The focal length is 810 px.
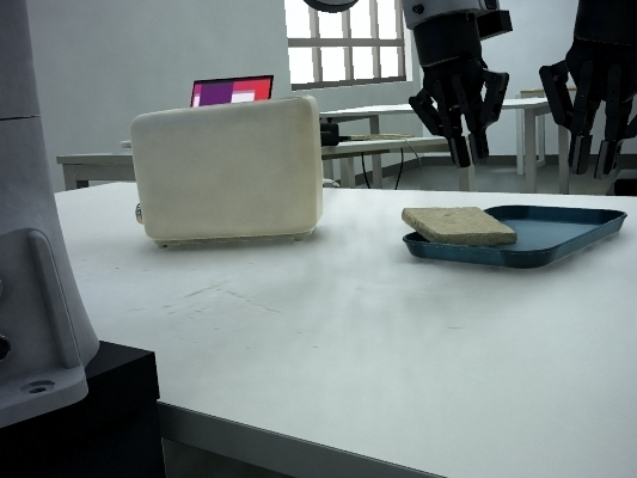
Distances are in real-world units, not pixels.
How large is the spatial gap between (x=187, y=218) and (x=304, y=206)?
0.460ft

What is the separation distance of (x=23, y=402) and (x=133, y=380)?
6.9 cm

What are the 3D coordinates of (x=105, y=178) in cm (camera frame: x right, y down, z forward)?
(-62.3, -17.7, 237.8)

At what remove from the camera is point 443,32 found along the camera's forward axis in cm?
91.5

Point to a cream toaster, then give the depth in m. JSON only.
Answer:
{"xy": [265, 173], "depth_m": 0.938}

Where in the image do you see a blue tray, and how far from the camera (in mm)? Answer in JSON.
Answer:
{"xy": [564, 233], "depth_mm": 881}

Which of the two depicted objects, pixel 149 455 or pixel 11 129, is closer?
pixel 11 129

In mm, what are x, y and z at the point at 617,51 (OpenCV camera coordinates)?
(270, -169, 723)

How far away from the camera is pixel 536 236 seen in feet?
2.89

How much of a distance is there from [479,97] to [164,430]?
23.75 inches

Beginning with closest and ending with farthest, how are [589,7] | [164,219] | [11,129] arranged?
[11,129], [589,7], [164,219]

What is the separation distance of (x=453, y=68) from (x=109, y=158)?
5.222 ft

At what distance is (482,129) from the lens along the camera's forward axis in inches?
36.99

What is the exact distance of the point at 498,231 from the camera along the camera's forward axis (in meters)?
0.84

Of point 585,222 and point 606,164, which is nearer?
point 606,164

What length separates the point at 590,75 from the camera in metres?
0.73

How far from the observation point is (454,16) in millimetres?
913

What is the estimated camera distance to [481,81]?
0.94m

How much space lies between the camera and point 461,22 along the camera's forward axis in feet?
3.00
